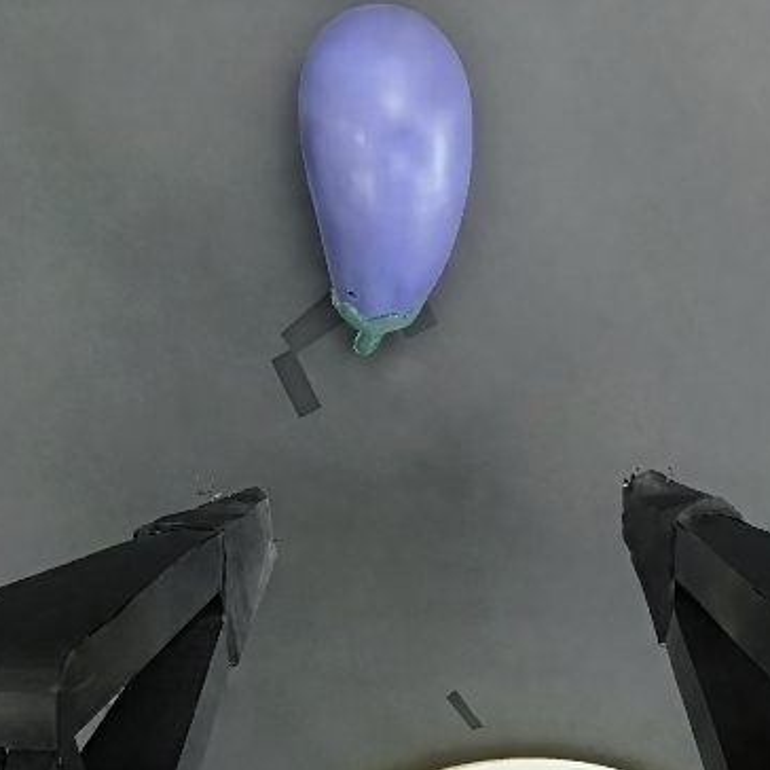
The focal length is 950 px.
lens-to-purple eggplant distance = 19.6 centimeters
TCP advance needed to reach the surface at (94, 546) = 9.8 centimeters
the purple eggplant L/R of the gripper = Left
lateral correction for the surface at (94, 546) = Left
